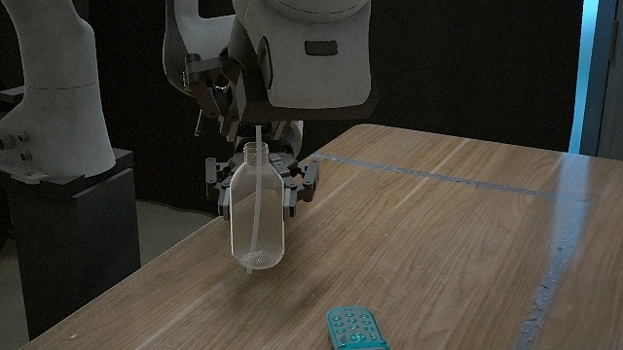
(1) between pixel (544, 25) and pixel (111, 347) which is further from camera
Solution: Pixel (544, 25)
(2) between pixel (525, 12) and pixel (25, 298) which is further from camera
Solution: Pixel (525, 12)
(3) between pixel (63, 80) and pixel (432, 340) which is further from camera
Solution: Pixel (63, 80)
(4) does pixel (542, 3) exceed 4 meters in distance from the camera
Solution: No
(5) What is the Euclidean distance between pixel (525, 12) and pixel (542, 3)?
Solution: 0.06 meters
